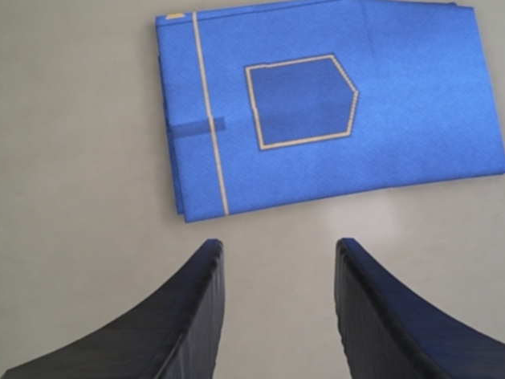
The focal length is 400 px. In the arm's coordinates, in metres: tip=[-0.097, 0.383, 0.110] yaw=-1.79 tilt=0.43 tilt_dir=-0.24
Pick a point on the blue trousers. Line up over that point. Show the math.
Blue trousers: at (364, 109)
Spot straight below the gripper: (270, 226)
Gap right in the picture ≈ 0.069 m
Gap up in the picture ≈ 0.087 m
Picture right, in the arm's axes = (cos(yaw), sin(yaw)) = (cos(-1.79), sin(-1.79)) = (-0.217, -0.976)
Picture up, in the arm's axes = (-sin(yaw), cos(yaw)) = (0.976, -0.217)
Move = gap right · picture right + gap up · picture up = 0.069 · (-0.217, -0.976) + 0.087 · (0.976, -0.217) = (0.070, -0.086) m
Target = tip + move = (-0.097, 0.383) + (0.070, -0.086) = (-0.027, 0.297) m
Distance to move = √(0.070² + (-0.086)²) = 0.111 m
Lined up before moving (within 0.02 m)? 0.111 ≥ 0.02, so no
